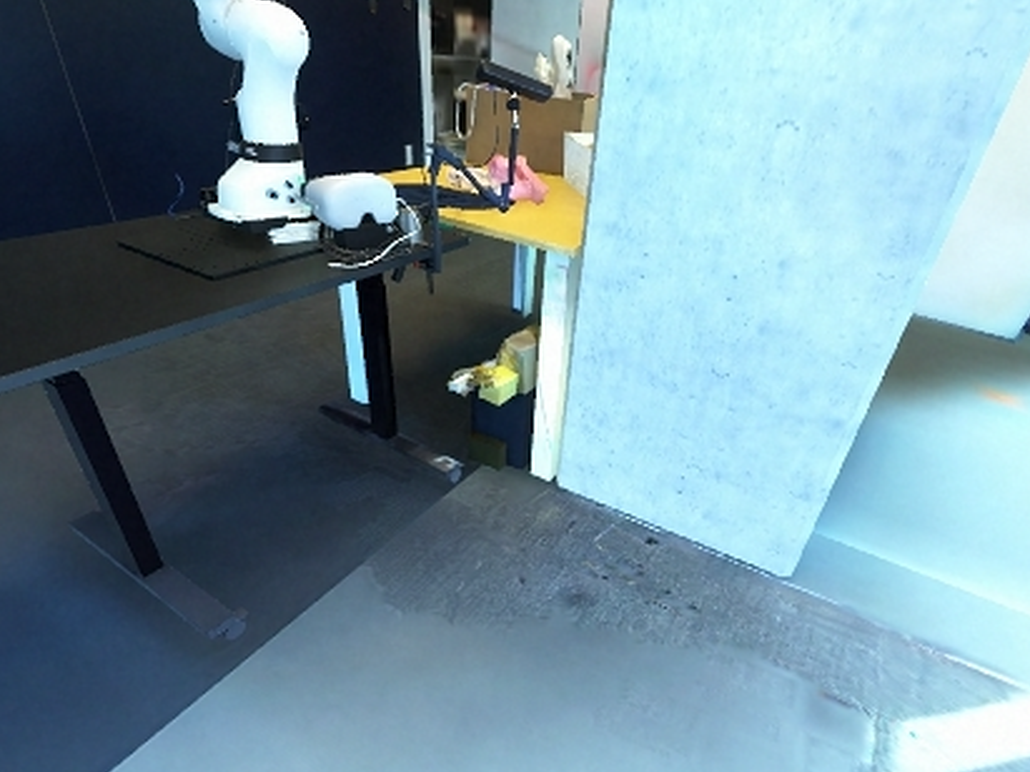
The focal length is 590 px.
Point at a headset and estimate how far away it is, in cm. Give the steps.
Position in the image: (362, 201)
Endpoints: (313, 211), (397, 211)
Apparent size = 397 - 313 = 84 px
True size ≈ 18.1 cm
Depth = focal length · true size / apparent size = 590 · 18.1 / 84 = 127.1 cm
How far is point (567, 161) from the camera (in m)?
2.18
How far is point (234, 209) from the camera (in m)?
1.28
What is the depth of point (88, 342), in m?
0.91
